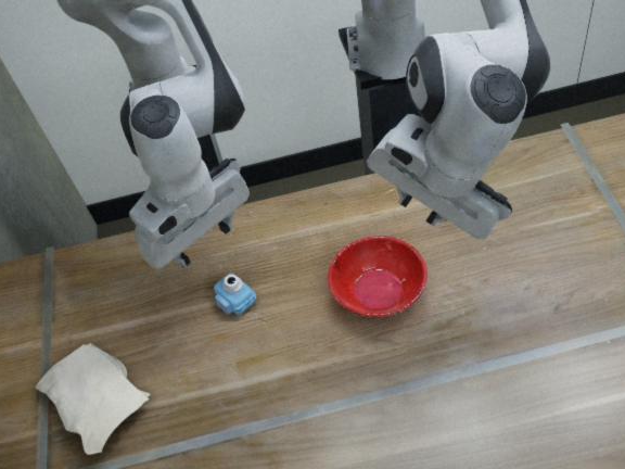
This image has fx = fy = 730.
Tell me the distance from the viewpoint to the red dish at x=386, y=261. 1.3 m
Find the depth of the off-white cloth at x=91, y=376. 1.2 m
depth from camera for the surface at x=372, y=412 1.1 m
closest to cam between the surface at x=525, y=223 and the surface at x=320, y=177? the surface at x=525, y=223
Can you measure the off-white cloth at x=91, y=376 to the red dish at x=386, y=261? 0.5 m
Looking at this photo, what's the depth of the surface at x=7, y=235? 1.8 m
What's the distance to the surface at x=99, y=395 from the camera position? 1.2 m
